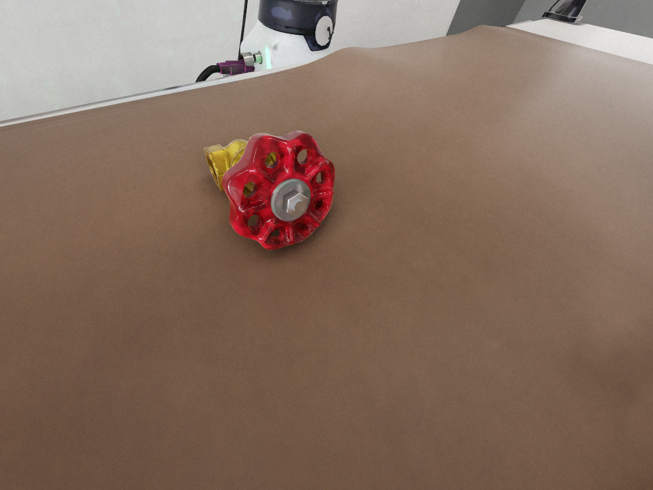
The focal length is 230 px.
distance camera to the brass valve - 3.5 in
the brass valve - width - 1.9 in
